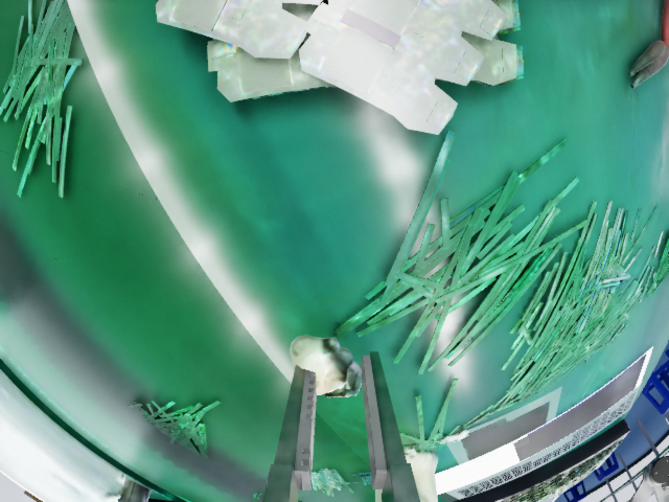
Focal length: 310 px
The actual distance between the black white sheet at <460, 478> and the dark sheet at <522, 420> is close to 5.8 inches.
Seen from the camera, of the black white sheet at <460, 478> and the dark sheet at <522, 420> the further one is the black white sheet.
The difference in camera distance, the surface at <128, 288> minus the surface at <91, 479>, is -3.8 inches.
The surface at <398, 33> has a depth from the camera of 3.2 inches.
